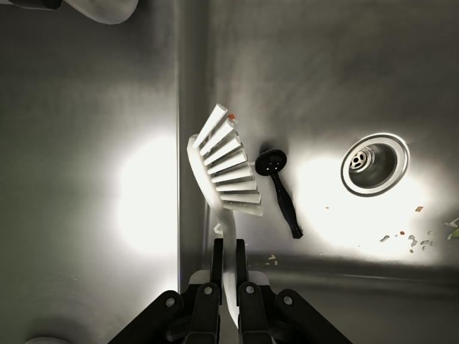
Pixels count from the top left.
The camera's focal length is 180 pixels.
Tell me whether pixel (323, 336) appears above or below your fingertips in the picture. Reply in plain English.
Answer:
Pixel (323, 336) appears below the fingertips in the picture.
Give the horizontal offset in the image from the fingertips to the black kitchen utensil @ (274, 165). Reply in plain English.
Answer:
3.2 inches right, approximately.
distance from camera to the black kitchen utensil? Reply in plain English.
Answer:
Close to 12.8 inches.
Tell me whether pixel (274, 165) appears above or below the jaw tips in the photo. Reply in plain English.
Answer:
In the photo, pixel (274, 165) is above the jaw tips.
